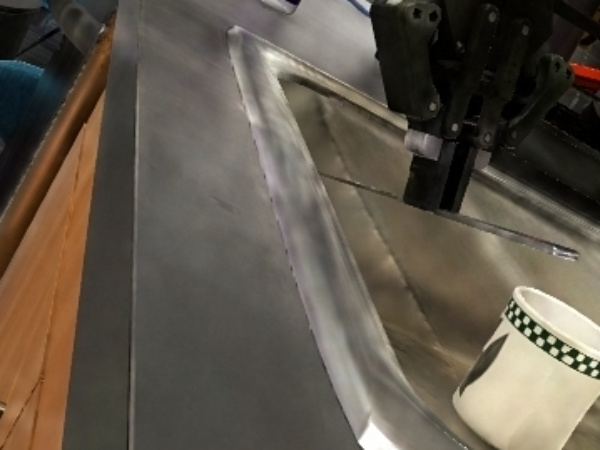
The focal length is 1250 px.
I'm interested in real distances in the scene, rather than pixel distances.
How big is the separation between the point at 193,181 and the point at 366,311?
0.284 ft

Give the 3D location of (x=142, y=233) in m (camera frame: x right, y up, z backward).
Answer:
(-0.046, -0.002, -0.372)

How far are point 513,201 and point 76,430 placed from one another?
573 millimetres

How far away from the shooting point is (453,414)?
773mm

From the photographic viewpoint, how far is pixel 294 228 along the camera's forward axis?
0.453 metres

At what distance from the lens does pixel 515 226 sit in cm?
85.4

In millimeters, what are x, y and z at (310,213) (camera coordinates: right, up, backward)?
(4, 4, -474)

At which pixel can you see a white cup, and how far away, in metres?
(518, 360), 0.750 metres

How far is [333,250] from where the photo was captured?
0.443m

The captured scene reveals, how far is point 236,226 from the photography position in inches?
16.87

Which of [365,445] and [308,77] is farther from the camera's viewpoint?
[308,77]

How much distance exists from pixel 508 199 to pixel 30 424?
402 mm

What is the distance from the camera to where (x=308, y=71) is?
0.821 metres

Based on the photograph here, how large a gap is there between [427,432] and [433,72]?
0.327m

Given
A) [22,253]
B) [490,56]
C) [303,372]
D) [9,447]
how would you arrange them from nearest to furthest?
[303,372] < [9,447] < [490,56] < [22,253]

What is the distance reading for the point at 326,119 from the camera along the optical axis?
0.811m

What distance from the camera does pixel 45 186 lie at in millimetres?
1051

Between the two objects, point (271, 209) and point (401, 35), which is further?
point (401, 35)
